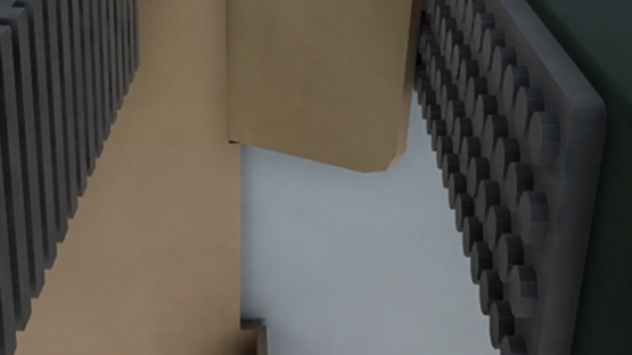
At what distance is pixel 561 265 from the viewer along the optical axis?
5.9 cm

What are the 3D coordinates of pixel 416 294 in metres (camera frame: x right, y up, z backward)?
(0.017, -0.019, -0.173)

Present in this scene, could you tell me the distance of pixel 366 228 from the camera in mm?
163

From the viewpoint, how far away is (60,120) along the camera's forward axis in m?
0.081

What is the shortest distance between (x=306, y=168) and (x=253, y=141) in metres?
0.015

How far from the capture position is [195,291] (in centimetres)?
16.4

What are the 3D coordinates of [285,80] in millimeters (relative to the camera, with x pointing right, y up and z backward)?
(-4, 13, -131)

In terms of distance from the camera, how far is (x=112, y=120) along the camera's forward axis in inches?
4.15

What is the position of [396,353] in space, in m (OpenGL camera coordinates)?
(0.014, -0.031, -0.180)

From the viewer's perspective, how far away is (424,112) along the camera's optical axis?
0.348ft

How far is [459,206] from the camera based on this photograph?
0.275 feet

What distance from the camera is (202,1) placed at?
0.135 metres

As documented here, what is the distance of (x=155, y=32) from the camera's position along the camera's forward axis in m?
0.137
